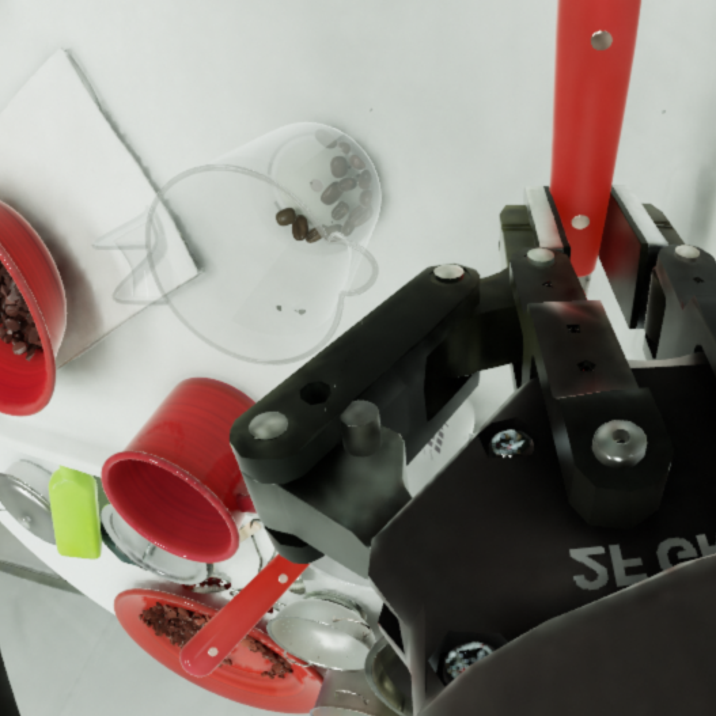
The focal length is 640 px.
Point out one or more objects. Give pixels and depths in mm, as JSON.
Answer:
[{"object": "red handled knife", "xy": [582, 14], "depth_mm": 106}, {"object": "clear jug", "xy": [243, 299], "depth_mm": 275}]

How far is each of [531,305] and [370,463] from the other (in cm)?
3.6

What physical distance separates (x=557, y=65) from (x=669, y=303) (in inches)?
2.17

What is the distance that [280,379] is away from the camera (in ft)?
1.243

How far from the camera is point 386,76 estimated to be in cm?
25.2

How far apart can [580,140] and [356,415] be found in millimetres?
83

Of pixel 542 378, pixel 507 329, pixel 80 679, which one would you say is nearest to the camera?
pixel 542 378

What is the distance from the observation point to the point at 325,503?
8.6cm

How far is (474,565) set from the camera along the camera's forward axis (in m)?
0.070

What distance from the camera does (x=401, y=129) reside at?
0.870 ft

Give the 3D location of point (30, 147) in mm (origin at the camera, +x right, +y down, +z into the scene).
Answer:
(-196, -114, 331)

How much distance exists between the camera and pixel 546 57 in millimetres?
227

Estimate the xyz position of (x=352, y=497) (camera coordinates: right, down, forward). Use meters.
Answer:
(-0.001, 0.019, 0.087)

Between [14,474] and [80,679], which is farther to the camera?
[80,679]

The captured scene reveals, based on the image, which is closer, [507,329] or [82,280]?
[507,329]

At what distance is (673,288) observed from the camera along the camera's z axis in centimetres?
10.7

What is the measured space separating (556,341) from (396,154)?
203 millimetres

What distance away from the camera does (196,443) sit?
35.3 centimetres
